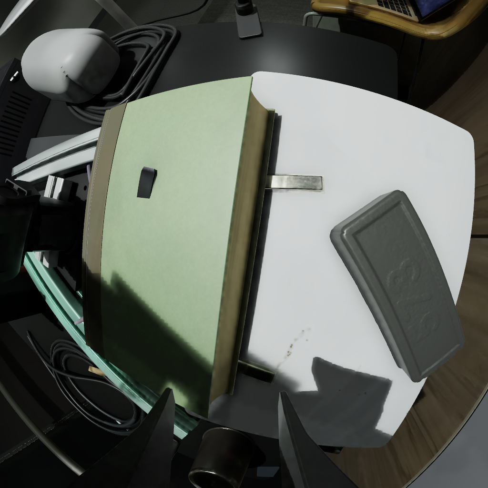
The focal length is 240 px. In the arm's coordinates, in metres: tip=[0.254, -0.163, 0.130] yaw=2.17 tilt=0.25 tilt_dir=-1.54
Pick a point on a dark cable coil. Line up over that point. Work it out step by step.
Dark cable coil: pixel (147, 80)
Going straight down, the gripper lands at: (250, 345)
Error right in the picture ≈ -0.134 m
Error up in the picture ≈ 0.273 m
Picture right, in the arm's axes = (cos(yaw), sin(yaw)) = (cos(2.17), sin(2.17)) = (-0.564, 0.826)
Picture up, in the arm's axes = (-sin(yaw), cos(yaw)) = (-0.826, -0.564)
Move = error right * picture right + error up * picture up = -0.134 * (-0.564, 0.826) + 0.273 * (-0.826, -0.564) = (-0.150, -0.265) m
Goal = tip + move = (0.254, -0.163) + (-0.150, -0.265) = (0.104, -0.428) m
Distance to move = sqrt((-0.150)^2 + (-0.265)^2) = 0.305 m
Lined up before moving (within 0.02 m)? 0.305 >= 0.02, so no
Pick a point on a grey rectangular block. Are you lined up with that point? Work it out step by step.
Grey rectangular block: pixel (395, 295)
Going straight down, the gripper lands at: (250, 345)
Error right in the picture ≈ 0.092 m
Error up in the picture ≈ 0.044 m
Picture right, in the arm's axes = (cos(yaw), sin(yaw)) = (cos(2.17), sin(2.17)) = (-0.564, 0.826)
Picture up, in the arm's axes = (-sin(yaw), cos(yaw)) = (-0.826, -0.564)
Move = error right * picture right + error up * picture up = 0.092 * (-0.564, 0.826) + 0.044 * (-0.826, -0.564) = (-0.088, 0.051) m
Goal = tip + move = (0.254, -0.163) + (-0.088, 0.051) = (0.166, -0.112) m
Distance to move = sqrt((-0.088)^2 + 0.051^2) = 0.102 m
Lined up (within 0.02 m)? 0.102 >= 0.02, so no
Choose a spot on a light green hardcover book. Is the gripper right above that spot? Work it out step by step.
Light green hardcover book: pixel (140, 263)
Going straight down, the gripper lands at: (250, 345)
Error right in the picture ≈ -0.066 m
Error up in the picture ≈ 0.062 m
Picture right, in the arm's axes = (cos(yaw), sin(yaw)) = (cos(2.17), sin(2.17)) = (-0.564, 0.826)
Picture up, in the arm's axes = (-sin(yaw), cos(yaw)) = (-0.826, -0.564)
Move = error right * picture right + error up * picture up = -0.066 * (-0.564, 0.826) + 0.062 * (-0.826, -0.564) = (-0.014, -0.089) m
Goal = tip + move = (0.254, -0.163) + (-0.014, -0.089) = (0.240, -0.252) m
Distance to move = sqrt((-0.014)^2 + (-0.089)^2) = 0.090 m
Lined up (within 0.02 m)? 0.090 >= 0.02, so no
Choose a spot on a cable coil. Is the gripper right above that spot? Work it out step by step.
Cable coil: pixel (86, 359)
Going straight down, the gripper lands at: (250, 345)
Error right in the picture ≈ -0.251 m
Error up in the picture ≈ -0.096 m
Picture right, in the arm's axes = (cos(yaw), sin(yaw)) = (cos(2.17), sin(2.17)) = (-0.564, 0.826)
Picture up, in the arm's axes = (-sin(yaw), cos(yaw)) = (-0.826, -0.564)
Move = error right * picture right + error up * picture up = -0.251 * (-0.564, 0.826) + (-0.096) * (-0.826, -0.564) = (0.221, -0.153) m
Goal = tip + move = (0.254, -0.163) + (0.221, -0.153) = (0.475, -0.316) m
Distance to move = sqrt(0.221^2 + (-0.153)^2) = 0.269 m
Lined up (within 0.02 m)? 0.269 >= 0.02, so no
